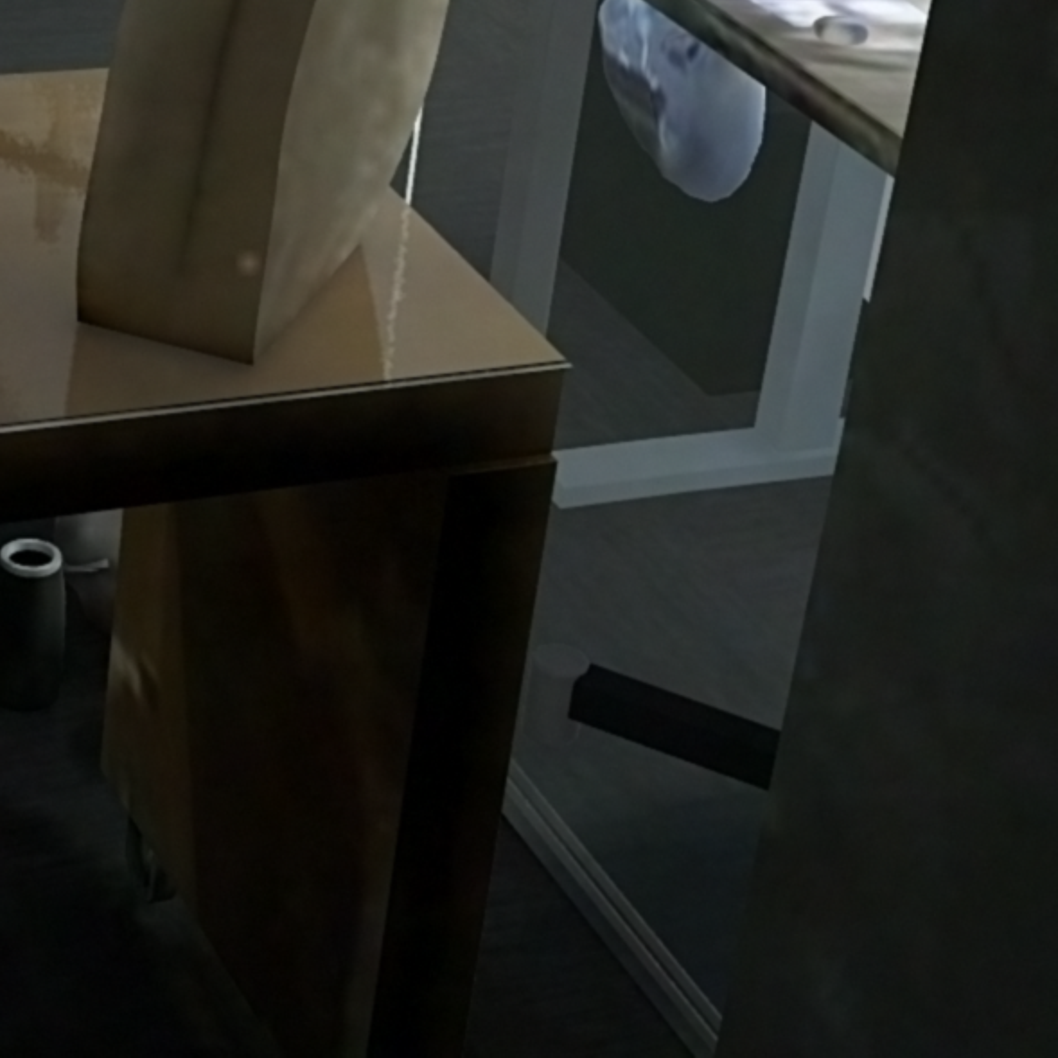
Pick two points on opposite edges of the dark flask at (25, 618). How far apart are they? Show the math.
Actual size ≈ 17.4 cm
Opposite edges: (25, 539), (25, 711)
Size in pixels = 711 - 539 = 172 px
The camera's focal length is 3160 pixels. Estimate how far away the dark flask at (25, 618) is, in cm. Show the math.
Depth = focal length · actual size / size in pixels = 3160 · 17.4 / 172 = 319.7 cm
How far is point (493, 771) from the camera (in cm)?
232.4
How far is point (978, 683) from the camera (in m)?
2.194
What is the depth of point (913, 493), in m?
2.241
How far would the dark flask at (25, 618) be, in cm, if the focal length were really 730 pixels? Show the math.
Depth = focal length · actual size / size in pixels = 730 · 17.4 / 172 = 73.8 cm
